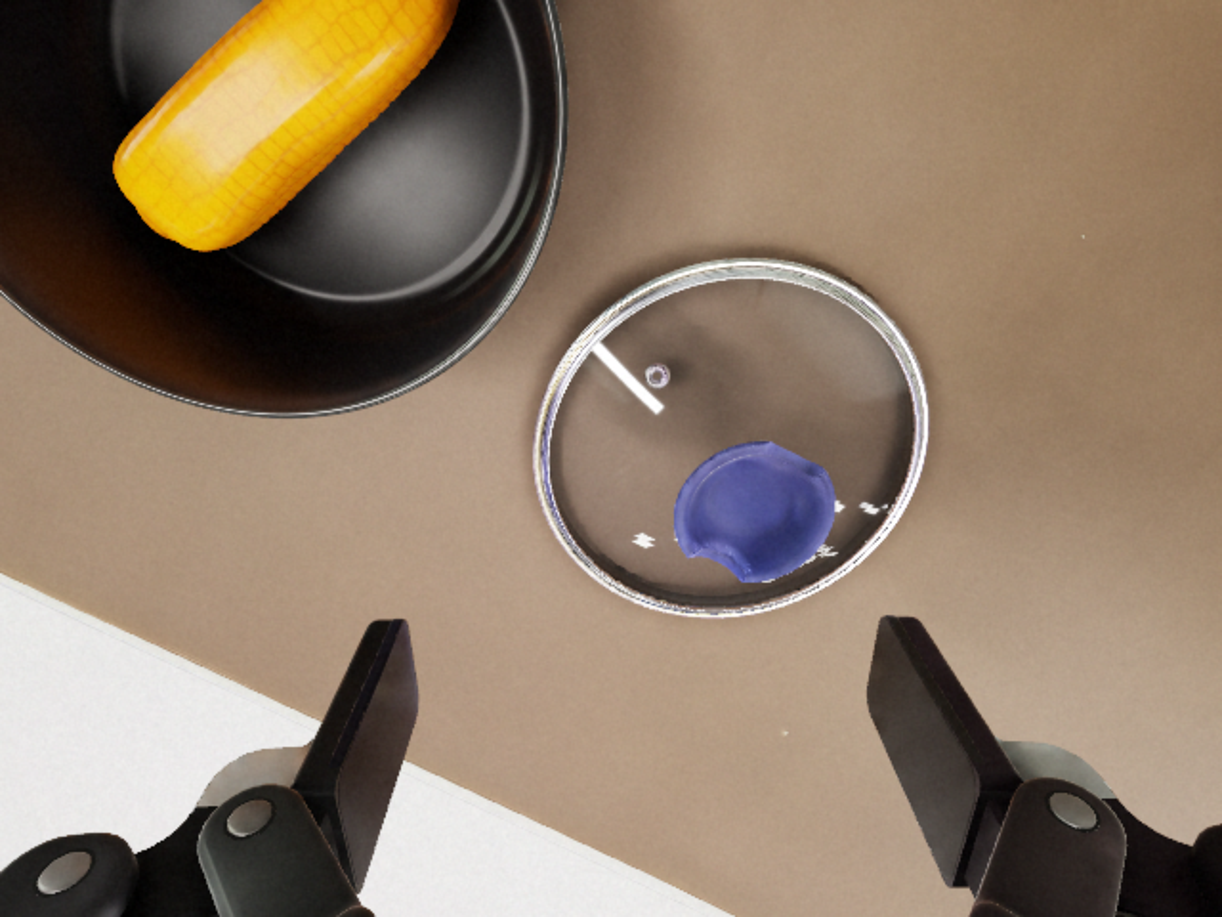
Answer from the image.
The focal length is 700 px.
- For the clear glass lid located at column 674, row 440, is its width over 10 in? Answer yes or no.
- no
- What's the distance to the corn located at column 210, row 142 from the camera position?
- Its depth is about 8.5 in.
